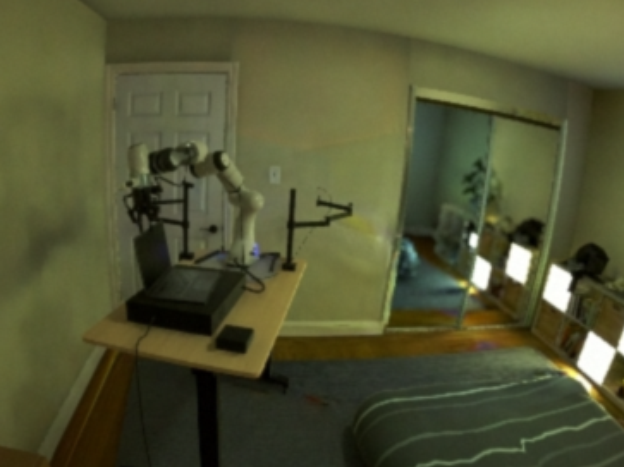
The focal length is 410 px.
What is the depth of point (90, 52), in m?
2.262
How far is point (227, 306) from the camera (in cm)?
160.6
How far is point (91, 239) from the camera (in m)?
2.633
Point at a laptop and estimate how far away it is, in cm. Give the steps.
Location: (150, 248)
Opposite edges: (132, 239), (205, 305)
Apparent span = sqrt((205 - 132)^2 + (305 - 239)^2) = 98 px
Physical span ≈ 36.6 cm
Distance from the camera = focal length * physical span / apparent span = 410 * 36.6 / 98 = 153.1 cm
